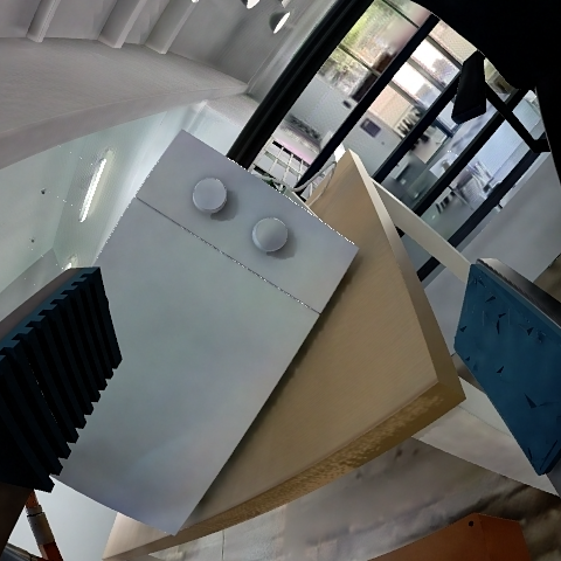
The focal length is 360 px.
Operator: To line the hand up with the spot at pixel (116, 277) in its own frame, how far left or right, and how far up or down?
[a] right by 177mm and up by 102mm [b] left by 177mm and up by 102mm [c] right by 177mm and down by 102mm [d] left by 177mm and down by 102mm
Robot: d
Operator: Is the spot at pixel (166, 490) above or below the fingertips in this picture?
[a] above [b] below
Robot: b
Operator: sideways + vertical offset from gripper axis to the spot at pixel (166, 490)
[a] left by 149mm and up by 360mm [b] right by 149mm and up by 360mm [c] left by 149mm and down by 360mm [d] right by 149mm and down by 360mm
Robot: c
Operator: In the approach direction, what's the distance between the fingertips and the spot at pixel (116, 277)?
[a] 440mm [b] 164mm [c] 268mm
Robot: c
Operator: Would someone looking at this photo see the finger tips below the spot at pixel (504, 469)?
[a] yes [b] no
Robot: b
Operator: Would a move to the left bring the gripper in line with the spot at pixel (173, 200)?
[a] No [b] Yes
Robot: b
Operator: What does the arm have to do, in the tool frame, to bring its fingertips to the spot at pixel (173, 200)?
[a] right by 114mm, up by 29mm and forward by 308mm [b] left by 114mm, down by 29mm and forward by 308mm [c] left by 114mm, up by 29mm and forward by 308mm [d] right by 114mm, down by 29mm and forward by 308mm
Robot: b
